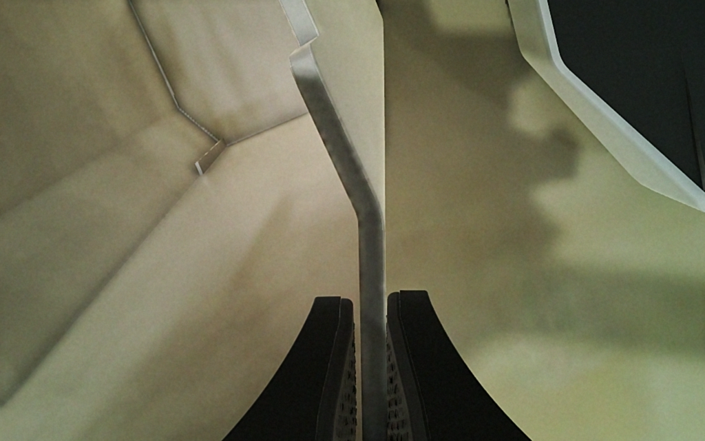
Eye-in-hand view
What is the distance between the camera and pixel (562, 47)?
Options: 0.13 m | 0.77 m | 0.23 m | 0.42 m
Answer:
0.42 m
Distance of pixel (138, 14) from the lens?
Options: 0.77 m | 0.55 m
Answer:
0.55 m
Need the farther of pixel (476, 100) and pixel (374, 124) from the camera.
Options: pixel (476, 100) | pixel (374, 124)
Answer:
pixel (476, 100)
